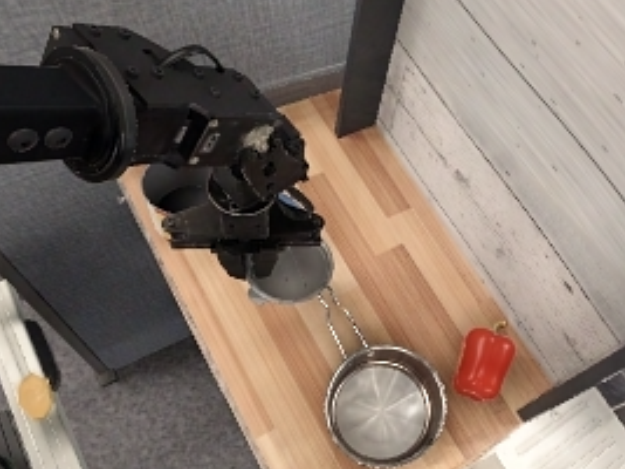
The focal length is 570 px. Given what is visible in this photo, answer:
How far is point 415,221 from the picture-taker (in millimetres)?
563

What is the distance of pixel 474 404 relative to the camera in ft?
1.55

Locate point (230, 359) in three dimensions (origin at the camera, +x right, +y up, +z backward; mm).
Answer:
(-61, -106, -489)

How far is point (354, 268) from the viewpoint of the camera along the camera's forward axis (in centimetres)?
53.5

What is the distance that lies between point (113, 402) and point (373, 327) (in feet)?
2.31

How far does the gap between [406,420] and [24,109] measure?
0.37 m

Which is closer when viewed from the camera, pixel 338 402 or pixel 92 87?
pixel 92 87

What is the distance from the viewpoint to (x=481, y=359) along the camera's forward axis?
1.484 ft

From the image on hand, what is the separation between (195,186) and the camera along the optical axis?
56.7cm

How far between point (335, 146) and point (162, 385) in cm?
65.8

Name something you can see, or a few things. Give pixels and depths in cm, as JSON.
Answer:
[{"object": "silver metal pan", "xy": [387, 397], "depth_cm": 47.4}, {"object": "red bell pepper", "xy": [499, 350], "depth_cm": 45.3}]

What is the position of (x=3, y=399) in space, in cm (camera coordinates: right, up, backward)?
(-49.3, -28.1, -105.7)

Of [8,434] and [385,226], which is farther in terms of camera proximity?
[385,226]

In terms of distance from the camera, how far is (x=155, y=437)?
1.03 meters

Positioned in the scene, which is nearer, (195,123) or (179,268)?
(195,123)

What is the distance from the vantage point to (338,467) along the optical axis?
448 mm

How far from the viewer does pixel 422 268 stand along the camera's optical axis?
21.17 inches

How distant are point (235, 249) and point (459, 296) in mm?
239
